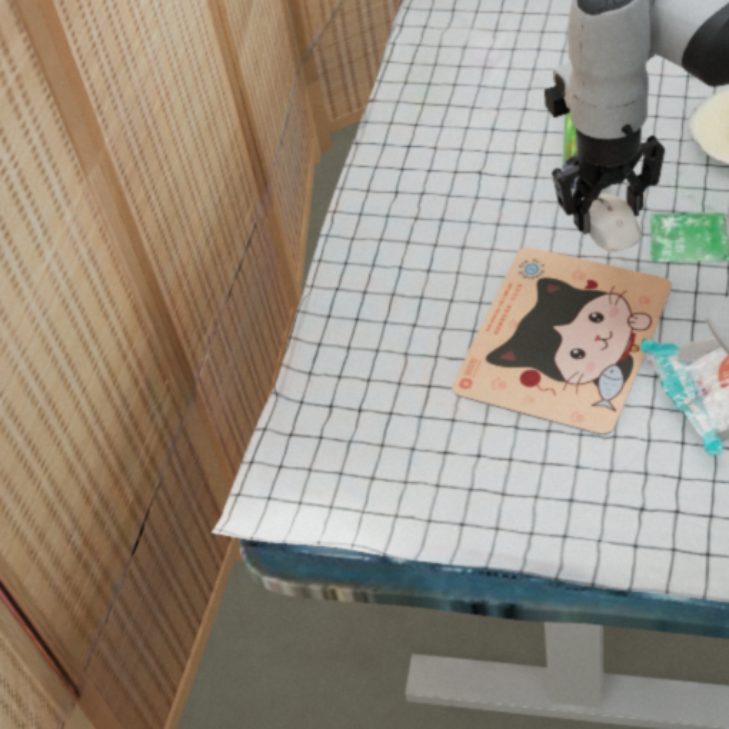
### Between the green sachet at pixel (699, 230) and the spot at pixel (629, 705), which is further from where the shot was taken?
spot at pixel (629, 705)

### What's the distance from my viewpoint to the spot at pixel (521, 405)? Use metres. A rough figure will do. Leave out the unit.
1.5

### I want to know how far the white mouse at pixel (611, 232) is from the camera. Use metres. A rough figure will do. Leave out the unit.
1.5

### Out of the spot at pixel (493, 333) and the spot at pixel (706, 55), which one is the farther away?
spot at pixel (493, 333)

